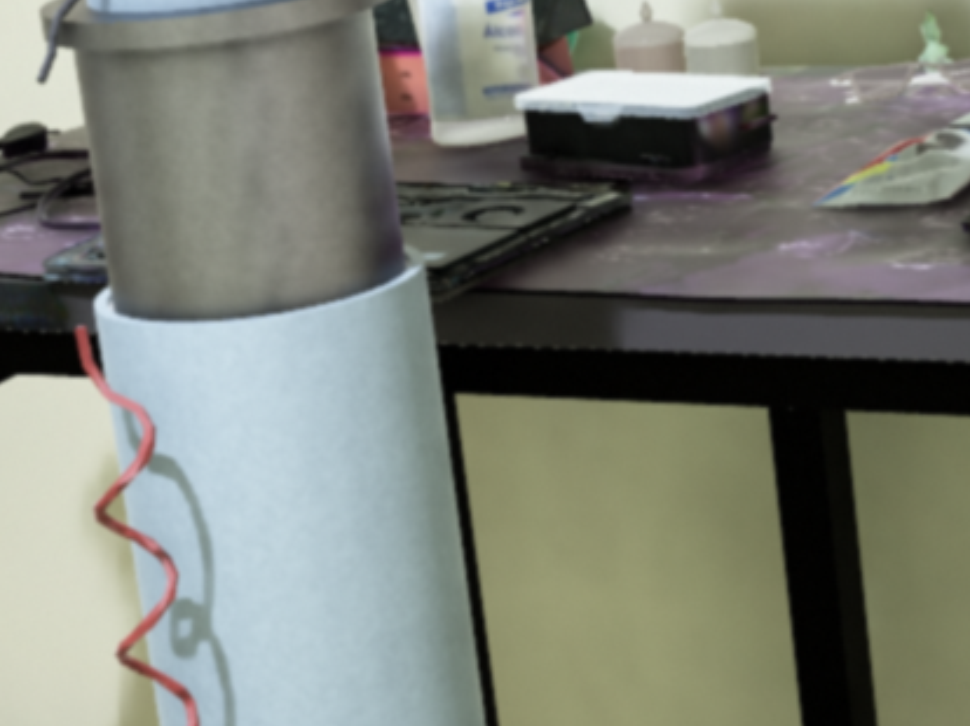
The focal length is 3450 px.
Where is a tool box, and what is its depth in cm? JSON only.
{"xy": [563, 137], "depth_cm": 230.1}
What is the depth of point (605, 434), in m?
2.81
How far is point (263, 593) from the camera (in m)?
1.78
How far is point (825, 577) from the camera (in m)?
2.60
